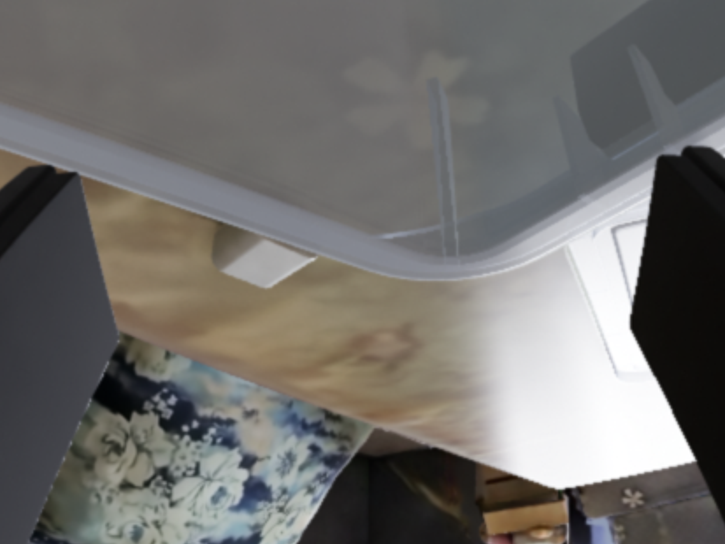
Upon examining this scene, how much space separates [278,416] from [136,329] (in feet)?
2.871

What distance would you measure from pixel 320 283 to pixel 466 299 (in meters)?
0.100

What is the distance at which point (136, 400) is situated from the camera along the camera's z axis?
3.674ft

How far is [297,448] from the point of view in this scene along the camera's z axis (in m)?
1.430

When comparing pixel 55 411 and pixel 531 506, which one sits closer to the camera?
pixel 55 411

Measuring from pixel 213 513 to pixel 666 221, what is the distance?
4.419ft

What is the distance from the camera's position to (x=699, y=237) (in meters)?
0.059

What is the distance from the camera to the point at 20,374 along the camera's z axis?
0.184ft

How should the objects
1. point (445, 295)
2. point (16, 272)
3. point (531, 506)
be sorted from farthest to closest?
point (531, 506) > point (445, 295) > point (16, 272)

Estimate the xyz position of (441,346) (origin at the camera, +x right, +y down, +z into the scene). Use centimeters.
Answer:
(6.1, 5.8, 53.6)

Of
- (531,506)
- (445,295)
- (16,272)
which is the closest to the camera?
(16,272)

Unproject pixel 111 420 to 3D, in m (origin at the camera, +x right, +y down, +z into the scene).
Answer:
(-0.429, 0.248, 1.115)

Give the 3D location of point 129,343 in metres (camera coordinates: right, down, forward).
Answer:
(-0.384, 0.114, 1.097)

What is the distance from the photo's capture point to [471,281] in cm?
44.2

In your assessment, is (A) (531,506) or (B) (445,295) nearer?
(B) (445,295)

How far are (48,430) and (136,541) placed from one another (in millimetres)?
1294

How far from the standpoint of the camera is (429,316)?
0.487 meters

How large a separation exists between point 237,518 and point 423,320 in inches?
40.07

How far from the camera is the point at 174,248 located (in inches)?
15.65

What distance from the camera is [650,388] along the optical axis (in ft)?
2.134

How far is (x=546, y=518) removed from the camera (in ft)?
5.046

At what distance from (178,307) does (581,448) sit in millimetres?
607
